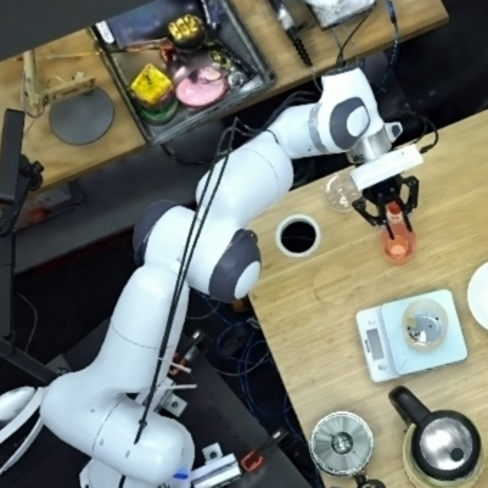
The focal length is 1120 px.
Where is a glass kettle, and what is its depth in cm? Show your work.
Pixel: (454, 459)
Endpoints: (404, 443), (479, 427)
Size in the image = √((479 - 404)² + (443 - 427)²) = 77 px
Real size ≈ 13.7 cm
Distance from the camera = focal length · real size / size in the image = 1120 · 13.7 / 77 = 199.3 cm
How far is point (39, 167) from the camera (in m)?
2.02
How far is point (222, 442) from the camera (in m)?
2.20
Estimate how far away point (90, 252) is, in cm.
313.7
